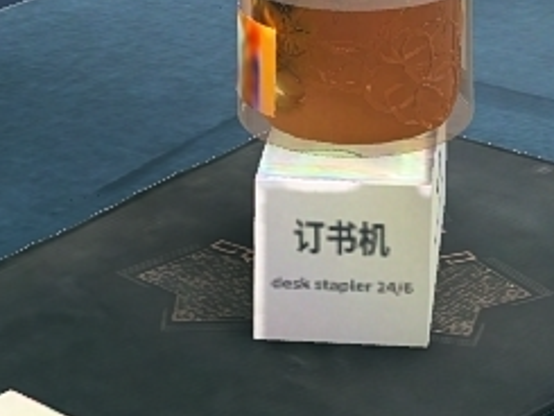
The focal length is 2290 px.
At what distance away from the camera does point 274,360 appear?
2.516 feet

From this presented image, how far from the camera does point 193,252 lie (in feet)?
2.780

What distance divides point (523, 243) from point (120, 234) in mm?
151

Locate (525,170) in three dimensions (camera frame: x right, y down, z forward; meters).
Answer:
(0.100, -0.015, 0.912)

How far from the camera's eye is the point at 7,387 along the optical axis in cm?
75.3

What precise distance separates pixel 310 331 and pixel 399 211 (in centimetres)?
5.5

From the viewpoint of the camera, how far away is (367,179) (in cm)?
75.3

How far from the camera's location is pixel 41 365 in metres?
0.767

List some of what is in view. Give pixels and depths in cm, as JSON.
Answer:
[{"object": "white box", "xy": [329, 252], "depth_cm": 76.3}]

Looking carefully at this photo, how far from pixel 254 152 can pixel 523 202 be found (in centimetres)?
11.8

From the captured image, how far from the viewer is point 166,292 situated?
2.678 ft

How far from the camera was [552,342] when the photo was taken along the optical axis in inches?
30.50

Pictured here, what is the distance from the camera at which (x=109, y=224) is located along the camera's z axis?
0.871 meters

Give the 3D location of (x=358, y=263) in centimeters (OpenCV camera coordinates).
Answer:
(2.7, 1.9, 76.3)
